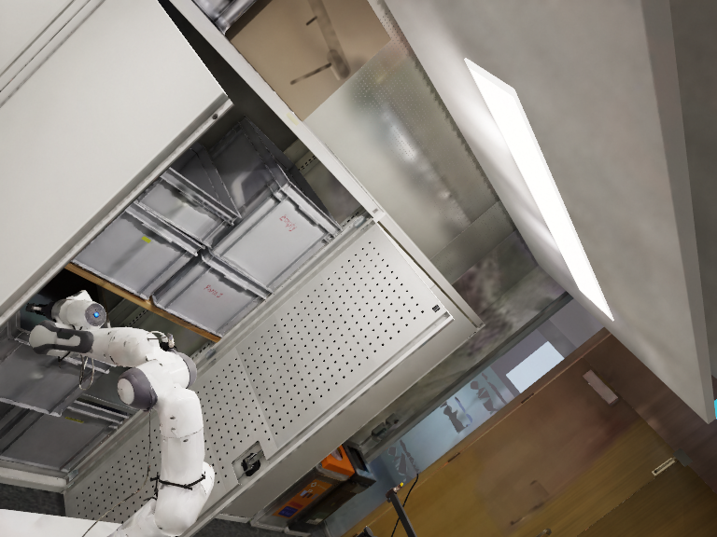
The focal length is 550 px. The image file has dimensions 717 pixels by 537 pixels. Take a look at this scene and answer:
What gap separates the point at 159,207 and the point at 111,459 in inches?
50.04

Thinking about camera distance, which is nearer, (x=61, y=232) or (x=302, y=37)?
(x=61, y=232)

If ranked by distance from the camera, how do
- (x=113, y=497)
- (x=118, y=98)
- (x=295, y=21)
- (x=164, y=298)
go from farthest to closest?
(x=113, y=497) > (x=164, y=298) > (x=295, y=21) > (x=118, y=98)

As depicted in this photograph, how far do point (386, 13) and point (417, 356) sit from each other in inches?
72.00

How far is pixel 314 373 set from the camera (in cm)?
212.2

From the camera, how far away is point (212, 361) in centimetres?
242.4

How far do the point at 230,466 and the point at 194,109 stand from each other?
1503mm

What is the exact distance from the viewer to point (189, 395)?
1.436 metres

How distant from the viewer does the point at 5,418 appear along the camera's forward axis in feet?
7.338

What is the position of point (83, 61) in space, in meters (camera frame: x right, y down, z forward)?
(-0.684, -0.514, 1.366)

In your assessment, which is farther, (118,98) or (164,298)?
(164,298)

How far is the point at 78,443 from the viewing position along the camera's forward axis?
98.42 inches

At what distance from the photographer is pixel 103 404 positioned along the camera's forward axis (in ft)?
7.883

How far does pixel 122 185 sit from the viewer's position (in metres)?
1.118

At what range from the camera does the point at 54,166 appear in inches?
49.47

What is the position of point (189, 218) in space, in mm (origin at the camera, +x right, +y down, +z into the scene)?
(-622, -183, 2017)

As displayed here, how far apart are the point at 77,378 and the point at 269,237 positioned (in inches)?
35.00
